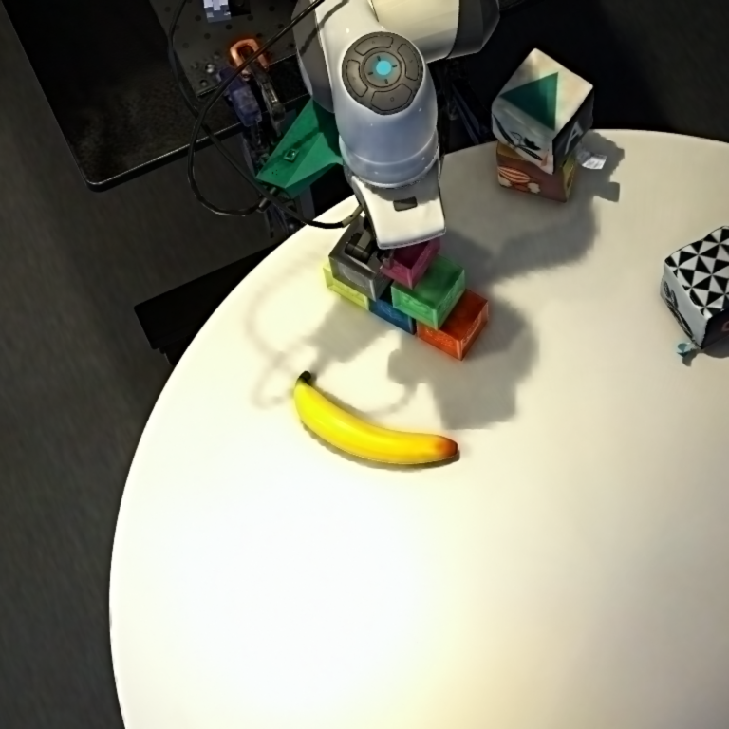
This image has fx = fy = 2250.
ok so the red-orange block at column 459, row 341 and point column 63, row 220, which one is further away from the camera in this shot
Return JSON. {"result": "point column 63, row 220"}
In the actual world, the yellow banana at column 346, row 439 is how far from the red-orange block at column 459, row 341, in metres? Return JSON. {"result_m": 0.15}
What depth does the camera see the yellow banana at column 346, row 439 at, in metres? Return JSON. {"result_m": 2.27}
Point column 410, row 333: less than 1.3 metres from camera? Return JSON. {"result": false}
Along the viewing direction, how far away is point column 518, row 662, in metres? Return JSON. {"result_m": 2.21}
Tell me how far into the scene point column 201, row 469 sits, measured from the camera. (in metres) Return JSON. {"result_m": 2.30}
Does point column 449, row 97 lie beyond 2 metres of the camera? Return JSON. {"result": true}
